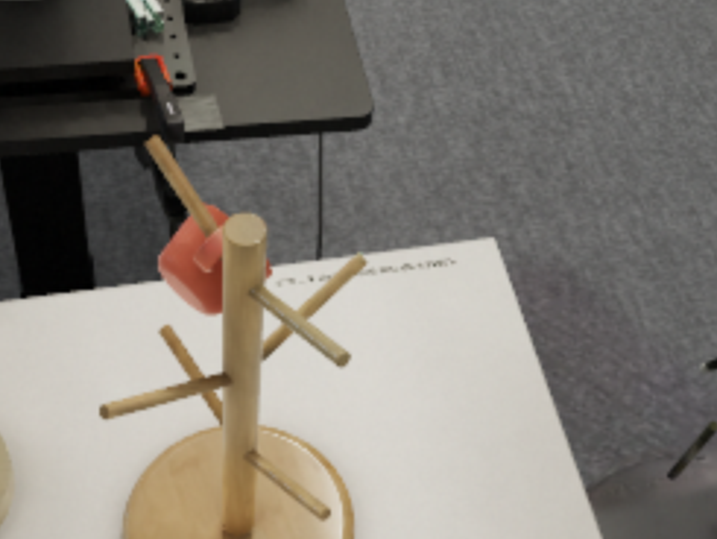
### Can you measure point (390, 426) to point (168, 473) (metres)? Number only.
0.17

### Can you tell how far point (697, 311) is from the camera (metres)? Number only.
2.02

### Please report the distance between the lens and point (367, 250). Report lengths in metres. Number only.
2.05

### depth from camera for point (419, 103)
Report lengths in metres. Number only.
2.25

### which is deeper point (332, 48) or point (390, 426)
point (332, 48)

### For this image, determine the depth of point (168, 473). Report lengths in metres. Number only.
0.95

